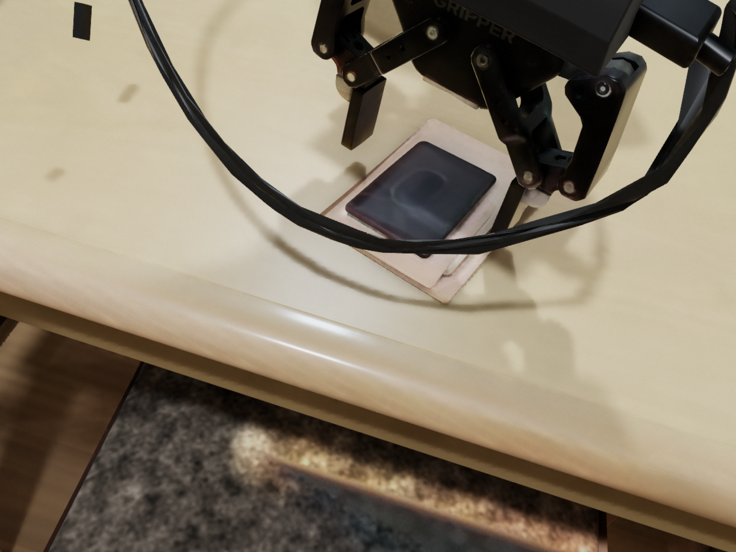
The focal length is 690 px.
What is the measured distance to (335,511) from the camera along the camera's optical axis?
0.575 m

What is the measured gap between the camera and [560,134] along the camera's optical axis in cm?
43.9

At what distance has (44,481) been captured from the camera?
1007mm

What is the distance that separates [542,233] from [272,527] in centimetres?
40.5

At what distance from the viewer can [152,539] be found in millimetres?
537

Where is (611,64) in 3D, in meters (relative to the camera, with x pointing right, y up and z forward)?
(0.096, 0.084, 0.274)

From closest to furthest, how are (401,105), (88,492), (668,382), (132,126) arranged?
(668,382)
(132,126)
(401,105)
(88,492)

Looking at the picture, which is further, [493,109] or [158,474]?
[158,474]

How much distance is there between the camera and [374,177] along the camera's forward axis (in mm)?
374

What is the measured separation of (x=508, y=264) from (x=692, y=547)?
0.447m

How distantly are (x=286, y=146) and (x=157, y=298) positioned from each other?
0.124 metres

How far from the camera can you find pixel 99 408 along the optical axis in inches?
43.11

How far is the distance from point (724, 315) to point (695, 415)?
2.82 inches

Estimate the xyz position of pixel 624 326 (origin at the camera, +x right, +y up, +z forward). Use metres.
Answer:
(0.126, -0.025, 0.340)

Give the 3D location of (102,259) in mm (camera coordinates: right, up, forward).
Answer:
(-120, 7, 313)

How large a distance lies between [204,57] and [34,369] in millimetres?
865

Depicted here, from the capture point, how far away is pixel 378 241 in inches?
10.20

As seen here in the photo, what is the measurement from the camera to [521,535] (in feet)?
1.940

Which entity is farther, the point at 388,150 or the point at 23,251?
the point at 388,150

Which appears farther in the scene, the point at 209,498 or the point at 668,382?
the point at 209,498

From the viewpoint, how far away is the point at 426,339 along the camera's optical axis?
0.315 metres

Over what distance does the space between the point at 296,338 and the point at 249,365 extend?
2.5 centimetres

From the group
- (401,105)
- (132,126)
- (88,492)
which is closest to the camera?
(132,126)
